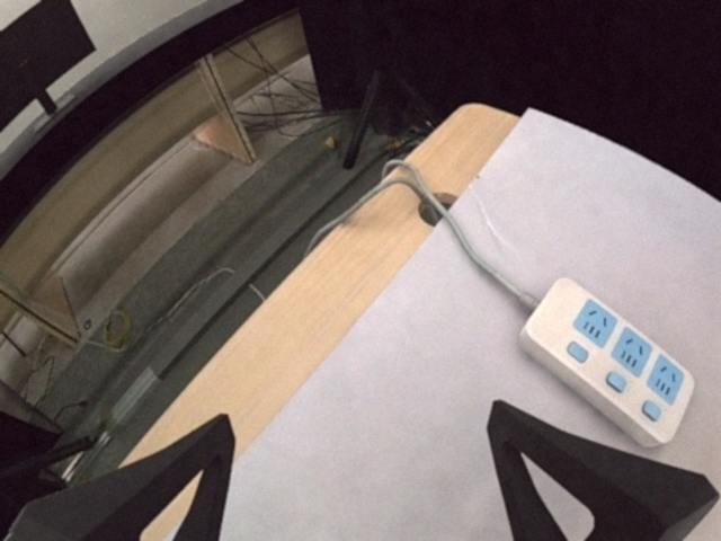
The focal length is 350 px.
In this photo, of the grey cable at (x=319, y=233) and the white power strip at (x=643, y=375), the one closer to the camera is the white power strip.
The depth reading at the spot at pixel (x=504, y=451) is 9.5 cm.
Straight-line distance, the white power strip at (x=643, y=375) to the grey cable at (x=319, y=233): 38.3 cm.
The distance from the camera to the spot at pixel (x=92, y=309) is 129.2 cm.
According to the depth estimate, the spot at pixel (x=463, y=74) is 126.3 cm from the camera.
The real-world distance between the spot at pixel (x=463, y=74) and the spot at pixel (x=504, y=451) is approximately 150.6 cm.
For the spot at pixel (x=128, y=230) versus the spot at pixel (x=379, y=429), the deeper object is the spot at pixel (x=128, y=230).
